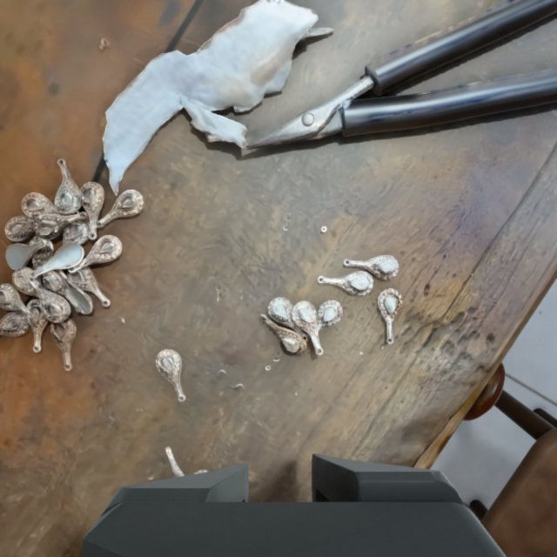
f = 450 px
1. Need depth of the black handled snips at x=331, y=121 from the camera. Spell it out.
one hundred seventy-seven millimetres
2. distance from the white scrap at x=254, y=62 to the black handled snips at x=331, y=121? Spell it out.
thirty-six millimetres
3. what depth is the white scrap at x=254, y=62 at
Spell it out.
one hundred sixty-six millimetres
4. How far into the scene is point x=479, y=192, counting from the camera? Spell it out.
one hundred eighty-seven millimetres
5. From where this photo was taken, how far away is point x=365, y=313? Spell it out.
one hundred ninety millimetres
6. What's the camera's distance to point x=246, y=158? Spell it out.
one hundred eighty-five millimetres
7. What is the depth value of point x=452, y=224? Spell it out.
one hundred eighty-eight millimetres
